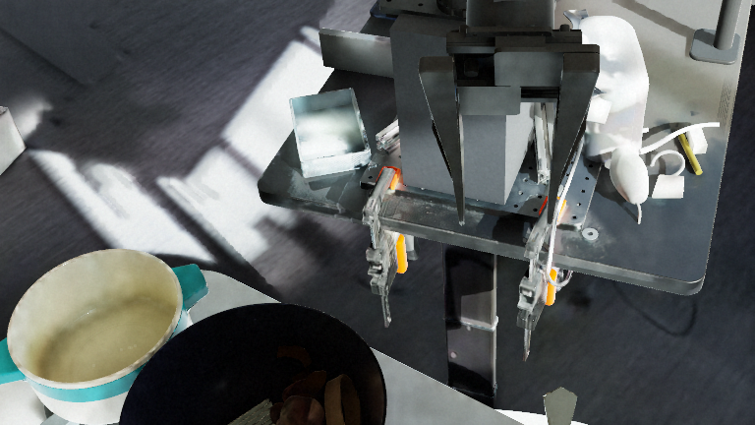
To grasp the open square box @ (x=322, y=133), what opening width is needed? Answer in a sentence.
Side to side, the width of the open square box @ (x=322, y=133) is about 9.8 cm.
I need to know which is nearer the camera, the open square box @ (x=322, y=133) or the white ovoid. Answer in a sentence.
In this photo, of the open square box @ (x=322, y=133) and the white ovoid, the one closer to the camera is the white ovoid.
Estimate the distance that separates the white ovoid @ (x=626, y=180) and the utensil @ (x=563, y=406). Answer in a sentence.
Taking depth into account, the white ovoid @ (x=626, y=180) and the utensil @ (x=563, y=406) are 61.1 cm apart.
